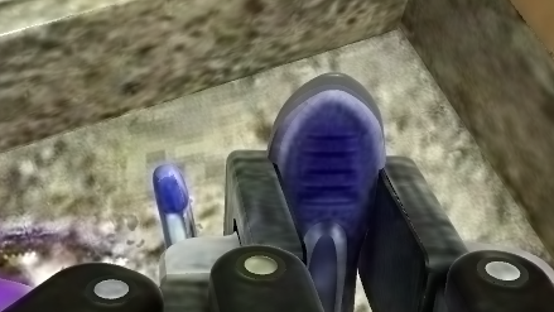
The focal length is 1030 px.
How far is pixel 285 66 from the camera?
484 millimetres

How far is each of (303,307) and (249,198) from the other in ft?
0.110

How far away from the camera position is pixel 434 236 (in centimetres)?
14.3

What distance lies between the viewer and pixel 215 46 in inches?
17.53

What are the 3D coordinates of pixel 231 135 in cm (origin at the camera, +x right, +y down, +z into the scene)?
(-2.0, -0.9, 45.9)

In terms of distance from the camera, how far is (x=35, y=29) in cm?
38.3

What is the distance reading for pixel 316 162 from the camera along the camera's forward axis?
0.160 m

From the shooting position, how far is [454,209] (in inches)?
17.83

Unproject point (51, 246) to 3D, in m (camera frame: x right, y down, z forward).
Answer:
(-0.093, 0.038, 0.419)

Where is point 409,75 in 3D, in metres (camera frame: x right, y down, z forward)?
(0.061, -0.038, 0.490)

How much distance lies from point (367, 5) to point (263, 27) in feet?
0.176

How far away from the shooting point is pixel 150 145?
0.451 meters

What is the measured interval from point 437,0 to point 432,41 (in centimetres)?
2.2

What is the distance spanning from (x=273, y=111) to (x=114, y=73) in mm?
79

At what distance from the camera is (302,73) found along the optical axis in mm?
483

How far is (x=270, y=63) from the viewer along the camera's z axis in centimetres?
47.7
